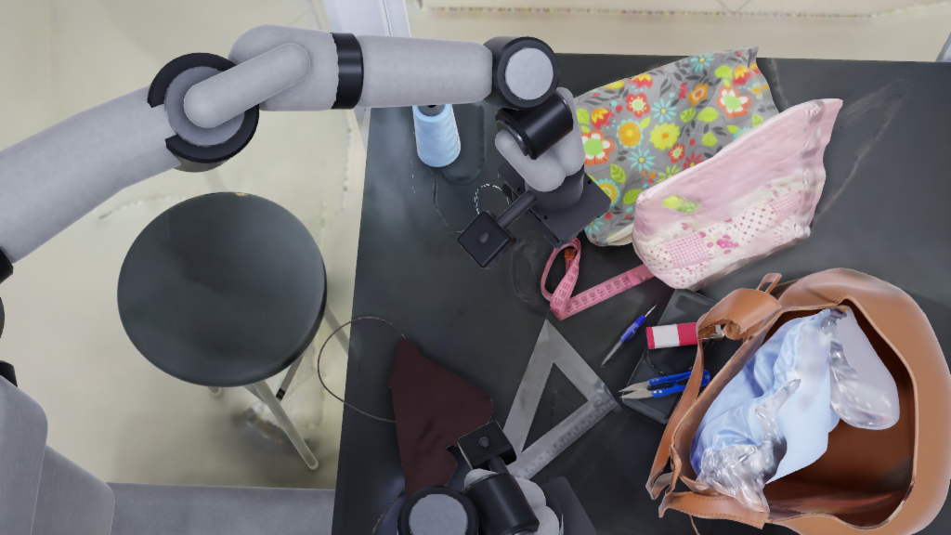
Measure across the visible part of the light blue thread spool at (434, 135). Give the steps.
Actual size ≈ 4.7 cm
Edges: (416, 137), (457, 133)
Size in the image = √((457 - 416)² + (137 - 133)²) = 41 px
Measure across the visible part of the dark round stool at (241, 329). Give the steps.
Actual size ≈ 26.3 cm
Edges: (204, 386), (307, 229)
Size in the image = √((307 - 204)² + (386 - 229)²) = 188 px
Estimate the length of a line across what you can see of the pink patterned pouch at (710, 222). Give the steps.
Actual size ≈ 22.7 cm
Edges: (643, 261), (822, 158)
Size in the image = √((822 - 643)² + (261 - 158)²) = 207 px
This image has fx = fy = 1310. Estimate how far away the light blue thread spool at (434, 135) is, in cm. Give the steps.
Depth = focal length × actual size / size in the image = 1310 × 4.7 / 41 = 150.2 cm
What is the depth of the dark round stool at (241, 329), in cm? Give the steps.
Depth = focal length × actual size / size in the image = 1310 × 26.3 / 188 = 183.3 cm
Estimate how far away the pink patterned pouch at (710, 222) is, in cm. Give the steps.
Depth = focal length × actual size / size in the image = 1310 × 22.7 / 207 = 143.7 cm
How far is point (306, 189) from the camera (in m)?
2.534
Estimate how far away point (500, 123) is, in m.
1.189
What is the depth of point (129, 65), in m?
2.653
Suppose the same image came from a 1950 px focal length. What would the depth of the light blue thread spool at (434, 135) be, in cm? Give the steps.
Depth = focal length × actual size / size in the image = 1950 × 4.7 / 41 = 223.5 cm
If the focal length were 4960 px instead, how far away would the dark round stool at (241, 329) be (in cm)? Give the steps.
Depth = focal length × actual size / size in the image = 4960 × 26.3 / 188 = 693.9 cm
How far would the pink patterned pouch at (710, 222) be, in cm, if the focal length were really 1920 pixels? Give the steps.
Depth = focal length × actual size / size in the image = 1920 × 22.7 / 207 = 210.6 cm
